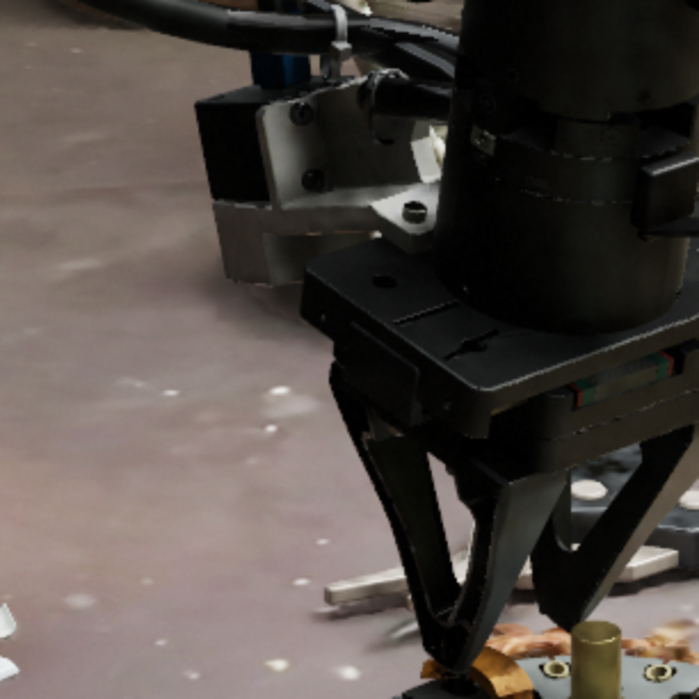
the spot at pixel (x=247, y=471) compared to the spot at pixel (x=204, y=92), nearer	spot at pixel (x=247, y=471)
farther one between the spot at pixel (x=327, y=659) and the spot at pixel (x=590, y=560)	spot at pixel (x=327, y=659)
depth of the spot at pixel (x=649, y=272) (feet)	3.8
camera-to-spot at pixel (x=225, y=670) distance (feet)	4.8
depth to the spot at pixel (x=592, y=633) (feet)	3.9
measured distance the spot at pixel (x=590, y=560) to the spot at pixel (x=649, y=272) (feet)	0.3
